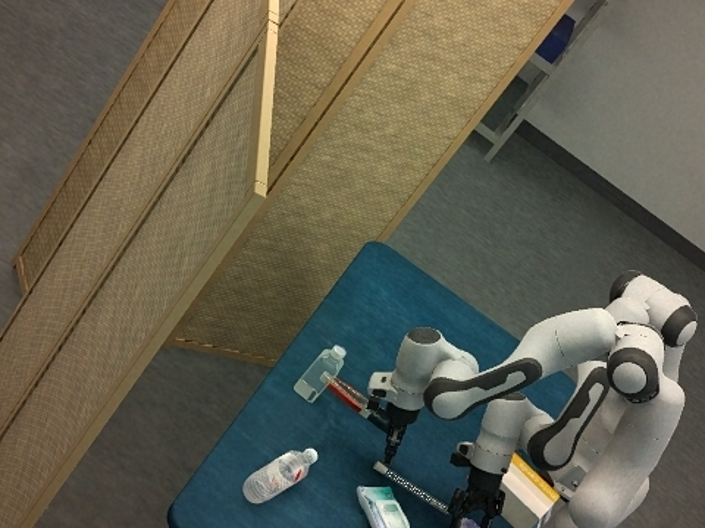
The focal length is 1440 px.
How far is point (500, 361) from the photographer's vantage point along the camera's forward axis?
3904 millimetres

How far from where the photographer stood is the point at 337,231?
4184 mm

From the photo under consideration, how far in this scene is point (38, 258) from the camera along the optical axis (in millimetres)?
4100

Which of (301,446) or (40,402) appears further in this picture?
(301,446)

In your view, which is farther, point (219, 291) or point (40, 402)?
point (219, 291)

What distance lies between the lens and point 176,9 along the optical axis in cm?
370.3

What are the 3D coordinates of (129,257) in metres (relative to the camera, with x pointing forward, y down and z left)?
(2.448, -0.011, 0.378)

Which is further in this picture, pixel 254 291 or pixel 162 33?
pixel 254 291

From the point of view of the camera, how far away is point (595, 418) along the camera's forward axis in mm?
3552

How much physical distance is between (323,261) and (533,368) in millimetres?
1413

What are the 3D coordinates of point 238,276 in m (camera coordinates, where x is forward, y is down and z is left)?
(4.211, 0.037, 0.333)

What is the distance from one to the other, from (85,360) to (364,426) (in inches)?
43.14

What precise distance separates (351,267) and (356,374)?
42.6 cm

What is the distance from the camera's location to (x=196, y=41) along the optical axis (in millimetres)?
2742

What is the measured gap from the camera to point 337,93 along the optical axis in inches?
150.36

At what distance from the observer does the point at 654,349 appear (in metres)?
2.907

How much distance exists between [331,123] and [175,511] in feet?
4.578
